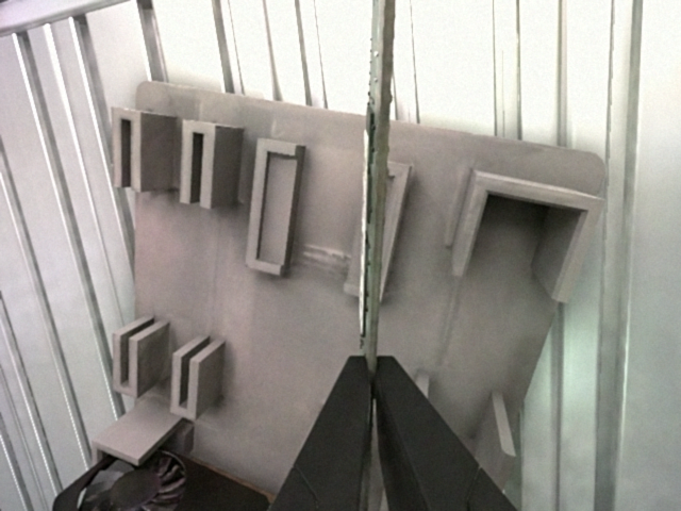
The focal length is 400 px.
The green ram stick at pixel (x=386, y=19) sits 2.2 inches from the camera.
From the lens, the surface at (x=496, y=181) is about 4.8 inches away.
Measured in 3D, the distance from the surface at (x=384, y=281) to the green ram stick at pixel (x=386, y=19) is 4.7 inches.
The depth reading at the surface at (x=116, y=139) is 6.8 inches.
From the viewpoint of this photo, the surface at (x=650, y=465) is 7.0 inches away.
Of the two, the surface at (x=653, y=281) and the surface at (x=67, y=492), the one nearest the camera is the surface at (x=653, y=281).
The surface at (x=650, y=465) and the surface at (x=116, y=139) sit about 10.9 inches from each other.
